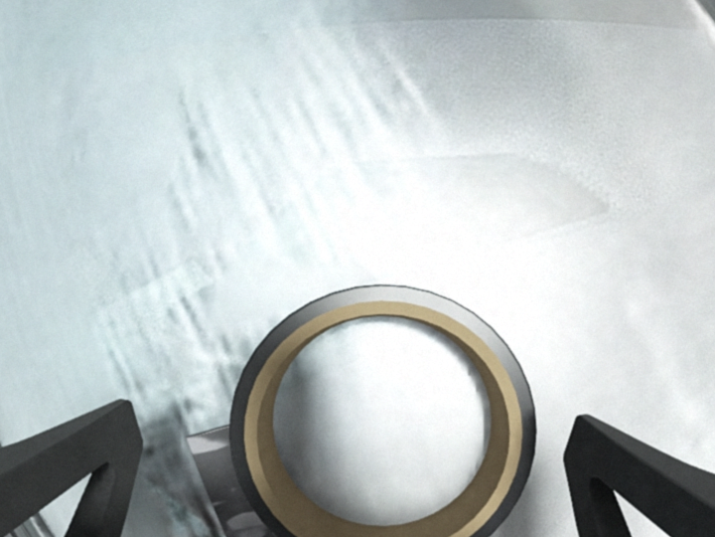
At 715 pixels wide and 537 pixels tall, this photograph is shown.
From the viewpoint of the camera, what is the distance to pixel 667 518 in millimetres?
62

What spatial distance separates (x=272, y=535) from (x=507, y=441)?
7.9 cm

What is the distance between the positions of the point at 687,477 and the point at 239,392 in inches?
4.22

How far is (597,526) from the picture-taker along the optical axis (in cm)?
8.5

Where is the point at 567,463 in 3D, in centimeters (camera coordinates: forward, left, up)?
(10.2, -4.7, -4.6)

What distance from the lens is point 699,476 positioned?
6.2 cm

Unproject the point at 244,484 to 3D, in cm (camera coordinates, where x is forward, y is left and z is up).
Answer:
(12.7, 3.1, -6.0)

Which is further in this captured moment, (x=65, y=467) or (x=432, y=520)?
(x=432, y=520)

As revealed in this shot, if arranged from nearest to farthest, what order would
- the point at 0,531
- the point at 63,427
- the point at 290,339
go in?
the point at 0,531 < the point at 63,427 < the point at 290,339

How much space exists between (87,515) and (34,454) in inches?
1.08

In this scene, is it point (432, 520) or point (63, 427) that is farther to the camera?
point (432, 520)

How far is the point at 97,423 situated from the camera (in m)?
0.086

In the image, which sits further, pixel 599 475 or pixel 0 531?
pixel 599 475

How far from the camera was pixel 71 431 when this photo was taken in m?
0.079

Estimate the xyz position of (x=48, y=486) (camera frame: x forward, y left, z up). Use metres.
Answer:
(0.068, 0.052, -0.037)

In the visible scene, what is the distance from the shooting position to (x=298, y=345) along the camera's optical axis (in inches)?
5.16

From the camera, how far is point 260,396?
0.426 ft

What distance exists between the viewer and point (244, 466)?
0.419 ft

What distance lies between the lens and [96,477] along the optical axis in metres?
0.091

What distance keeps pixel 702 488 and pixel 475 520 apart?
77 millimetres

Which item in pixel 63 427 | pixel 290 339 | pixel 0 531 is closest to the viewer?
pixel 0 531

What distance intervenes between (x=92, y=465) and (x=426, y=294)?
0.091 meters
